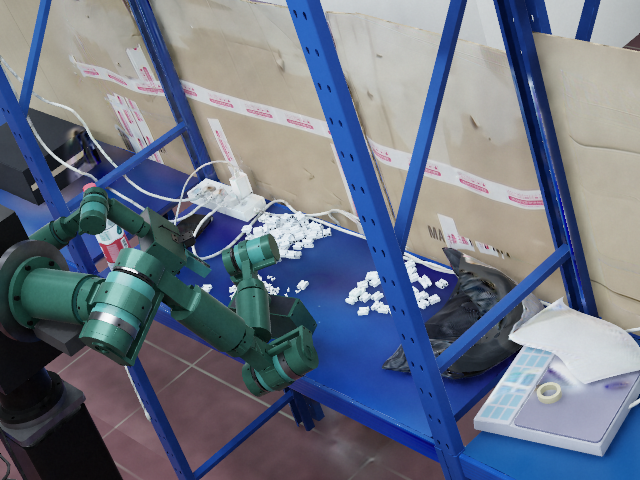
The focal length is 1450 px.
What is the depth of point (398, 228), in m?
2.322
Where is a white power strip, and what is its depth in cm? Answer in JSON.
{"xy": [247, 210], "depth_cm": 334.6}
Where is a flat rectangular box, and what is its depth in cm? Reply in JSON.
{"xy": [584, 429], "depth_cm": 244.1}
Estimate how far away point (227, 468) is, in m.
3.967
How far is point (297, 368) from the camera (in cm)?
242.8
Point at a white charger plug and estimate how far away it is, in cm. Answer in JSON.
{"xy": [243, 191], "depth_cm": 337.8}
